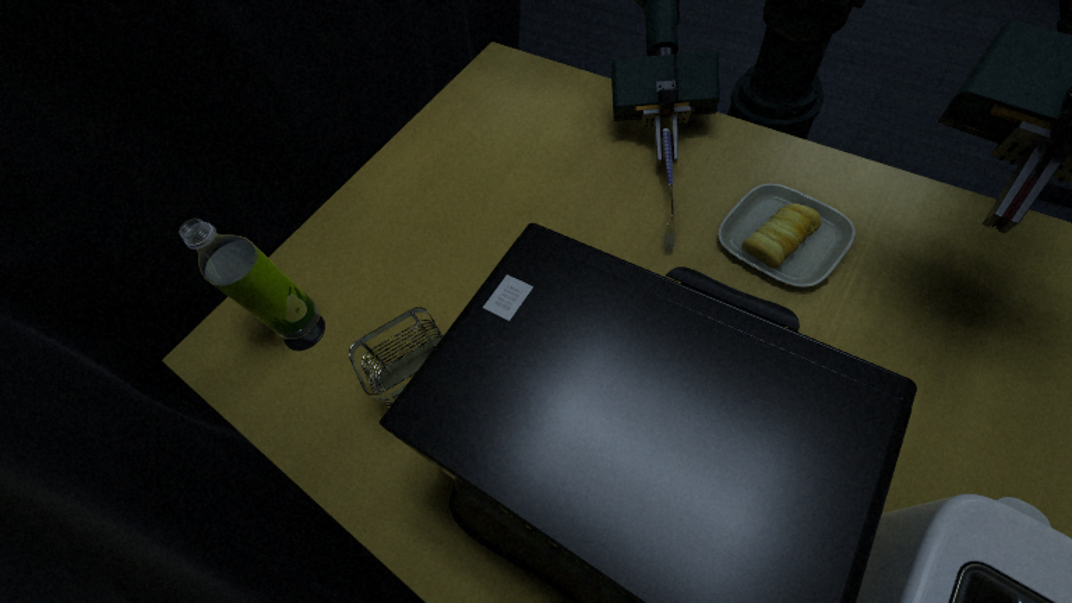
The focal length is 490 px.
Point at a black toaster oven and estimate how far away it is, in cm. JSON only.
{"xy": [624, 377], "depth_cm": 39.3}
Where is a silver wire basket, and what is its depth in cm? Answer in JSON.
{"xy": [413, 359], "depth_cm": 64.0}
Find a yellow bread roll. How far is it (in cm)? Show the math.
Pixel: (771, 236)
Edges: (769, 219), (797, 248)
Size in the image = sqrt((797 - 769)^2 + (248 - 219)^2) = 40 px
Real size ≈ 5.3 cm
Depth = focal length * real size / size in the image = 490 * 5.3 / 40 = 64.9 cm
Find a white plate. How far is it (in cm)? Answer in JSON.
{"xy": [810, 264], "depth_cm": 64.0}
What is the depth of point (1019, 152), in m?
0.393
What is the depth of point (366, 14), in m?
1.193
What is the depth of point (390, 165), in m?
0.840
